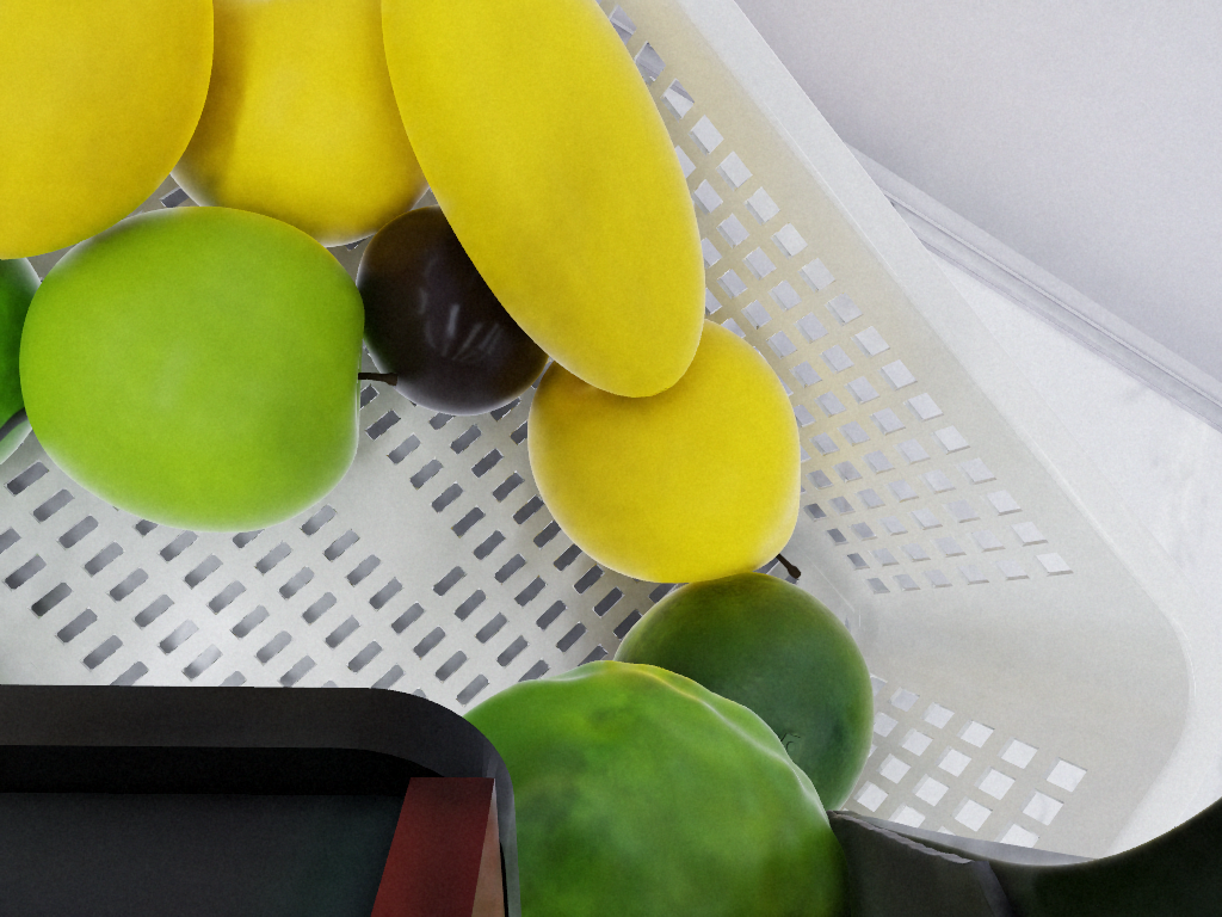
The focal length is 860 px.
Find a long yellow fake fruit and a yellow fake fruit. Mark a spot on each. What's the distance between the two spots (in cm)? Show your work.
Long yellow fake fruit: pixel (622, 234), depth ≈ 16.9 cm
Yellow fake fruit: pixel (702, 463), depth ≈ 20.1 cm
Difference across the image ≈ 4.9 cm
Depth difference = 20.1 - 16.9 = 3.2 cm
Straight-line distance = √(difference across the image² + depth difference²) = √(4.9² + 3.2²) = 5.9 cm
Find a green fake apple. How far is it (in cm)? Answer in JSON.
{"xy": [140, 381], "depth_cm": 16.8}
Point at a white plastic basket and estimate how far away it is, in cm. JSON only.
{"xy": [982, 653], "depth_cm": 25.1}
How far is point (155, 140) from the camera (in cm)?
16.3
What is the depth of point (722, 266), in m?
0.227
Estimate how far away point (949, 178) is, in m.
0.323
